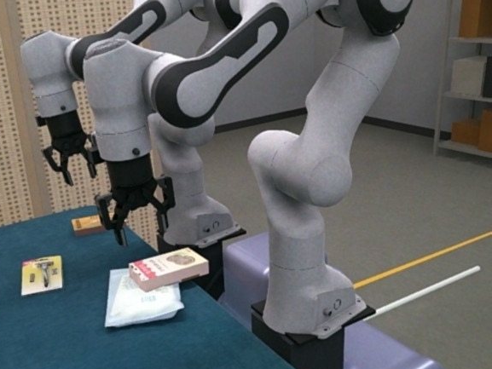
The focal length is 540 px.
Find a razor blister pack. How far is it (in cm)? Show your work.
Position in the image: (33, 279)
Edge pixels: (22, 279), (62, 271)
Apparent size = √((62 - 22)² + (279 - 271)²) = 41 px
True size ≈ 9.9 cm
Depth = focal length × true size / apparent size = 540 × 9.9 / 41 = 130.4 cm
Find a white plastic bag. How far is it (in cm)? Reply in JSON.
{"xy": [128, 310], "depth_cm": 115.7}
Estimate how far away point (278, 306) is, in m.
1.08
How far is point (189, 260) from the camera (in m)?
1.30
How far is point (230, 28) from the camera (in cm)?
135.3
